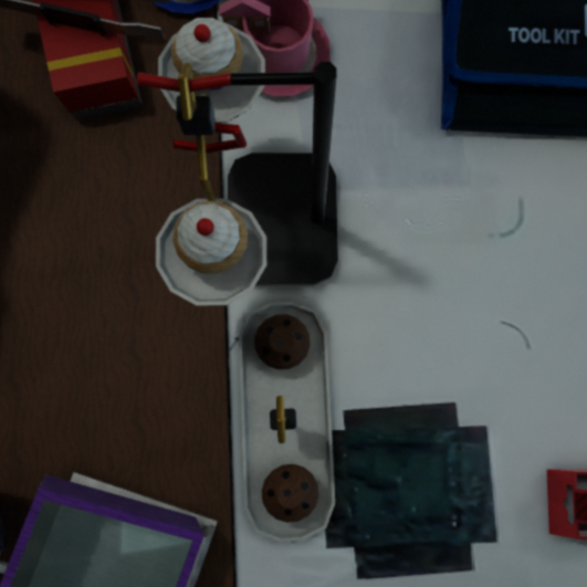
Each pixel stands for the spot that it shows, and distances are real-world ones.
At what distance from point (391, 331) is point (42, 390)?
1.041ft

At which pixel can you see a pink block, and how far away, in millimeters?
[237,7], 618 millimeters

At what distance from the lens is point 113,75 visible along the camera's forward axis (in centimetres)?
62.5

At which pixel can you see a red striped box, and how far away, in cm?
(90, 70), 62.6 cm

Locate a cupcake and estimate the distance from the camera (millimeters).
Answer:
(223,239), 453 millimeters

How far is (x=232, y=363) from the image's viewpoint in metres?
0.64

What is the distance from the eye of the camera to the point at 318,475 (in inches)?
24.22

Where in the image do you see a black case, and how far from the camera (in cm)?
[505, 44], 63.7 cm

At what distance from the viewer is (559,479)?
0.60 m

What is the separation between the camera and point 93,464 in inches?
24.57

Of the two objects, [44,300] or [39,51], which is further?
[39,51]

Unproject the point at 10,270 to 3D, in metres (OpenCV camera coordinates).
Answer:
(-0.253, -0.019, 0.657)

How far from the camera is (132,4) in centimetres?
70.1

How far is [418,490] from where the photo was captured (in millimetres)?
614

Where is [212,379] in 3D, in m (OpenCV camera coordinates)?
(-0.071, 0.079, 0.635)

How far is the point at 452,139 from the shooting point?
67.2 centimetres

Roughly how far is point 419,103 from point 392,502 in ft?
1.24

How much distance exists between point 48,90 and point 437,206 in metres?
0.38

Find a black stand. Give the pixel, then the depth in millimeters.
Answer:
[254,184], 656 millimeters

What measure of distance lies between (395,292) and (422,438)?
13.7 cm
